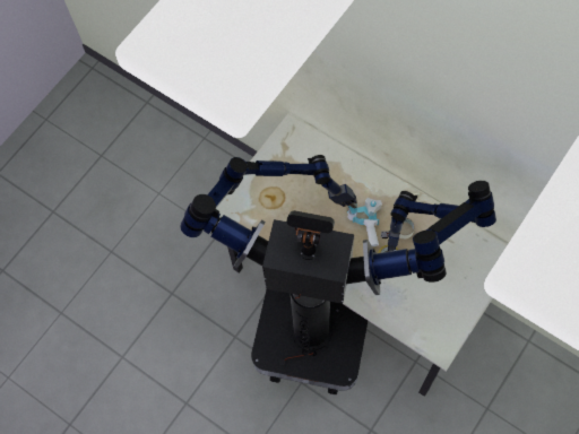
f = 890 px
the spot at pixel [282, 354] z distance from camera:
398 centimetres
the spot at pixel [477, 183] depth (from camera):
314 centimetres
the spot at pixel [482, 199]/the spot at pixel [264, 313] farther from lens:
the spot at pixel [264, 313]
camera-to-spot at pixel [300, 280] distance:
310 centimetres
